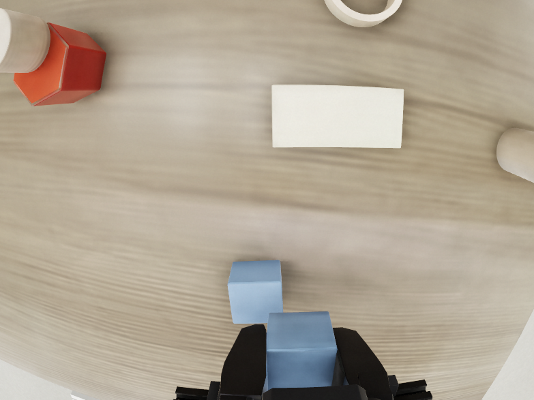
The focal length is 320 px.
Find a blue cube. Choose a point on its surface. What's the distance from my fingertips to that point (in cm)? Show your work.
Where the fingertips would meet: at (298, 339), depth ≈ 14.5 cm
Blue cube: at (254, 299), depth ≈ 17.0 cm
Ahead = object depth - fingertip depth = 17.0 - 14.5 = 2.5 cm
Right of the fingertips ≈ -2.3 cm
Down from the fingertips ≈ -1.2 cm
Straight-line distance = sqrt(ahead^2 + right^2 + down^2) = sqrt(2.5^2 + (-2.3)^2 + (-1.2)^2) = 3.6 cm
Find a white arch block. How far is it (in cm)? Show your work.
Pixel: (303, 114)
Edge pixels: (337, 85), (337, 147)
Size in pixels = 147 - 85 = 62 px
True size ≈ 2.8 cm
Depth = focal length * true size / size in pixels = 320 * 2.8 / 62 = 14.5 cm
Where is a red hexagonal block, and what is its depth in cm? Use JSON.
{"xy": [74, 61], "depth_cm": 12.7}
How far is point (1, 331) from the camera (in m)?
0.221
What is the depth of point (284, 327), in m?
0.135
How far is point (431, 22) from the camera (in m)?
0.152
